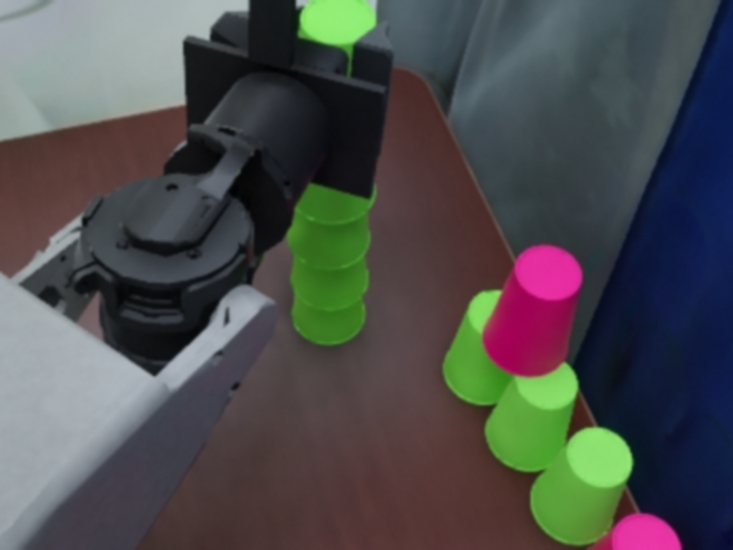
what depth is the green cup at (344, 319) at
In inches, please. Reply in plain English. -> Roughly 29 inches from the viewpoint.
Does the camera see pixel (336, 453) from a shorter distance than pixel (197, 411)? Yes or no? -> No.
From the camera, how far is pixel (420, 153) (inches)? Reply in plain English. -> Roughly 35 inches from the viewpoint.
Which one is closer up, pixel (445, 165) or pixel (245, 346)? Reply in plain English. -> Going with pixel (245, 346).
